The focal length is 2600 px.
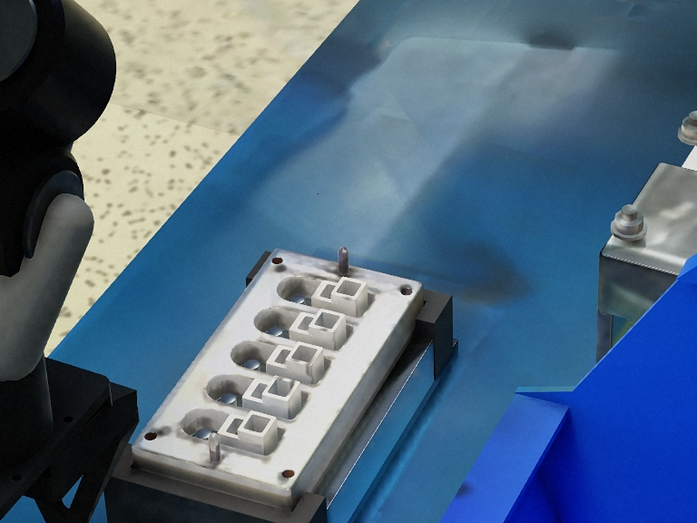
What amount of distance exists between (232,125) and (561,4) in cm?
146.5

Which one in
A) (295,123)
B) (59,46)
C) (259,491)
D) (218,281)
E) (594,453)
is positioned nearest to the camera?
(594,453)

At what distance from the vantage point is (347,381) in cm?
121.3

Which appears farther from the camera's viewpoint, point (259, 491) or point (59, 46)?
point (259, 491)

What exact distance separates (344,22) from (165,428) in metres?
0.44

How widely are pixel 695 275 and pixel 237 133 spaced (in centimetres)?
230.6

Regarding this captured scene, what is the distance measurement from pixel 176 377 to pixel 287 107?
0.793 ft

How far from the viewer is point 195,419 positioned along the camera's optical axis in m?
1.20

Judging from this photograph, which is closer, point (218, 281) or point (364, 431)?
point (364, 431)

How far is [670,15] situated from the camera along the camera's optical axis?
1555 millimetres

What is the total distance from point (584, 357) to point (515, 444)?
1.823 feet

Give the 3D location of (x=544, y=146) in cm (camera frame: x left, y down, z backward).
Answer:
(-11.0, -6.4, -145.3)

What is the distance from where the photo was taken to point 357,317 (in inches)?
49.41

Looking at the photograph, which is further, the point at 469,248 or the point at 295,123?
the point at 295,123

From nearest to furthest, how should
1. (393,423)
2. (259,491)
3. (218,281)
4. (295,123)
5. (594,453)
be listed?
(594,453) < (259,491) < (393,423) < (218,281) < (295,123)

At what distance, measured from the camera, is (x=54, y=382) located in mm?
1109

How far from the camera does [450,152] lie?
1.45 metres

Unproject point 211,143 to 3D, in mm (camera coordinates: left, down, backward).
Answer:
(157, -135, -2982)

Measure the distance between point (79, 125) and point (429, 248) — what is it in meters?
0.38

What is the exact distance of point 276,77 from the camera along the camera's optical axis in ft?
10.13

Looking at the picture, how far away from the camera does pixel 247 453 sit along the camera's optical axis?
3.857 ft

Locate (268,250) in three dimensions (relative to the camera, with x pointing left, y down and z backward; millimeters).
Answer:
(43, -6, -1387)

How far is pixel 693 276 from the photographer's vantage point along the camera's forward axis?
709mm
